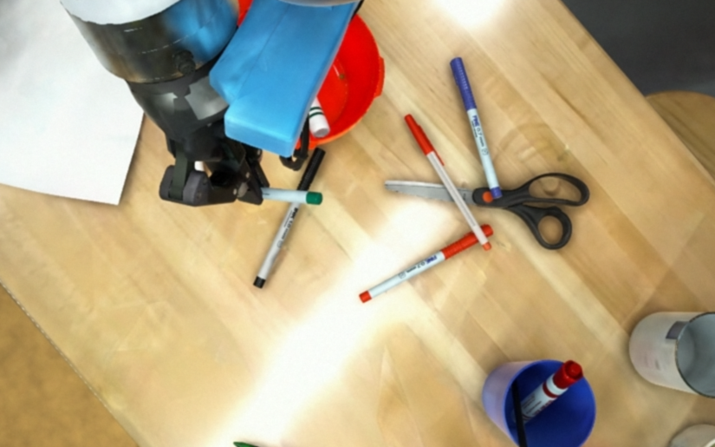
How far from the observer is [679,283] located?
0.80 metres

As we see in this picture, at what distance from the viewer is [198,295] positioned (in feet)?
2.41

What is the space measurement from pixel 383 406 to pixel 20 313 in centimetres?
53.7

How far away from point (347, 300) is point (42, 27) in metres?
0.38

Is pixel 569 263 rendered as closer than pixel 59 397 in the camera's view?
Yes

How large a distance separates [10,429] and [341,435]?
1.660 feet

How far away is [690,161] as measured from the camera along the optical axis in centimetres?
81.3

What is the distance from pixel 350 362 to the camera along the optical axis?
0.75m

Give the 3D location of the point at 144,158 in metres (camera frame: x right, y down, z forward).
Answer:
(-0.199, -0.061, 0.740)

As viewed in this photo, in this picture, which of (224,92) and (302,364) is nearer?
(224,92)

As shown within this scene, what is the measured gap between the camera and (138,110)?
2.425 feet

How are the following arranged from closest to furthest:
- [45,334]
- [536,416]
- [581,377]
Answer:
1. [581,377]
2. [45,334]
3. [536,416]

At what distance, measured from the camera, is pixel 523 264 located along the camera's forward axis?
0.78m

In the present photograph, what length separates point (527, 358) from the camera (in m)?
0.77

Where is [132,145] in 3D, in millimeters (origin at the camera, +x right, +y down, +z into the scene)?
(-209, -72, 734)

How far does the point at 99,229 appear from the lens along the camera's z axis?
72.9 cm

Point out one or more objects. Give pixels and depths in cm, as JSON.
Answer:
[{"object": "marker", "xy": [282, 193], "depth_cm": 58.8}, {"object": "scissors", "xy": [476, 197], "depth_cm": 76.4}]

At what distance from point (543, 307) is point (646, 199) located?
6.03 inches
